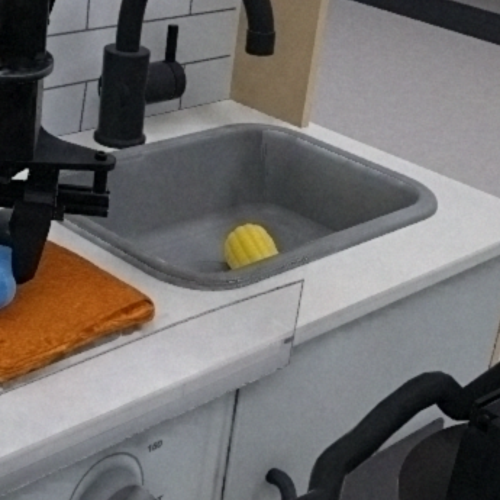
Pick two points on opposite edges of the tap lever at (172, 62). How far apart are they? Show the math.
Actual size ≈ 4.8 cm
Opposite edges: (168, 29), (178, 98)
Apparent size = √((178 - 168)² + (98 - 29)²) = 70 px
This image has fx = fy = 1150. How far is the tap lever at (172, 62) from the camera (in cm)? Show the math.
Depth = focal length · actual size / apparent size = 1150 · 4.8 / 70 = 78.9 cm
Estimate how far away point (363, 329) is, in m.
0.639
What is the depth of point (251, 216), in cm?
85.2
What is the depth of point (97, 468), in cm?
52.0
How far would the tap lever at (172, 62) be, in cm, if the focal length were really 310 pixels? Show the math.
Depth = focal length · actual size / apparent size = 310 · 4.8 / 70 = 21.3 cm
